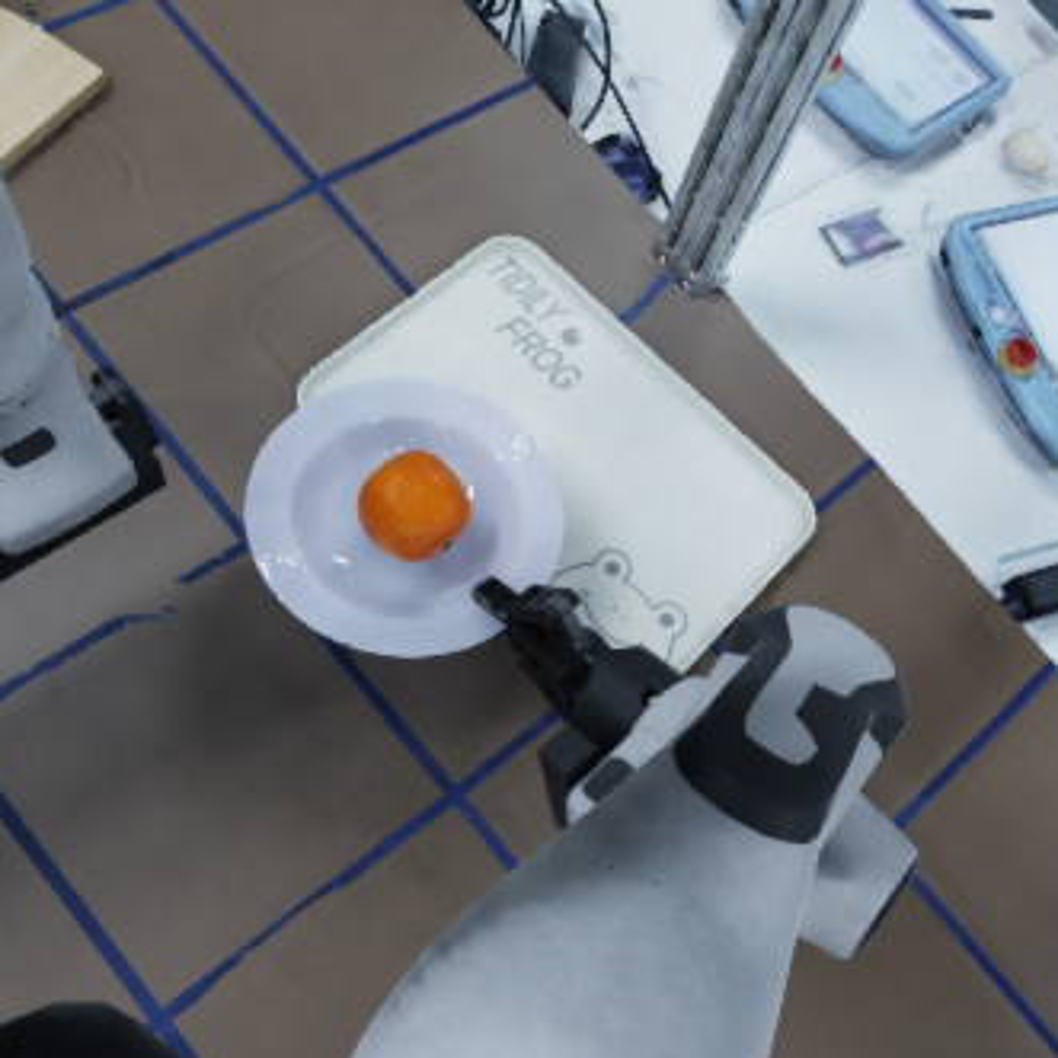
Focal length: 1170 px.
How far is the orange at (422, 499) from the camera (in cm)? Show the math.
True size: about 7.4 cm
Opposite edges: (375, 546), (452, 470)
Apparent size = sqrt((452 - 375)^2 + (546 - 470)^2) = 108 px
Depth = focal length * true size / apparent size = 1170 * 7.4 / 108 = 80.2 cm
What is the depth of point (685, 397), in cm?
101.5
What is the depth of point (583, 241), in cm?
105.6
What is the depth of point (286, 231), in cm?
98.4
